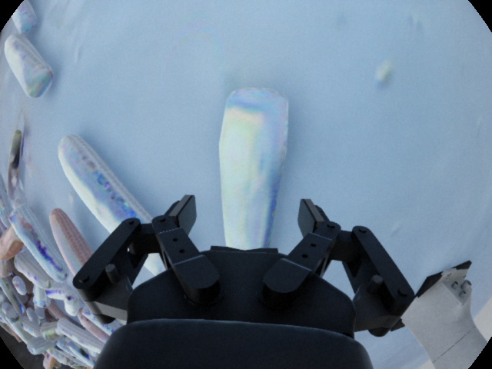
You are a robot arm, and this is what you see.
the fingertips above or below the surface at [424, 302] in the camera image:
above
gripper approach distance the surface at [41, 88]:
1.3 centimeters
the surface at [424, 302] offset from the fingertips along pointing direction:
0.8 centimeters
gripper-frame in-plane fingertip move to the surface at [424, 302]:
34.4 centimeters to the right, 22.2 centimeters down
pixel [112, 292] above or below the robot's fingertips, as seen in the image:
below
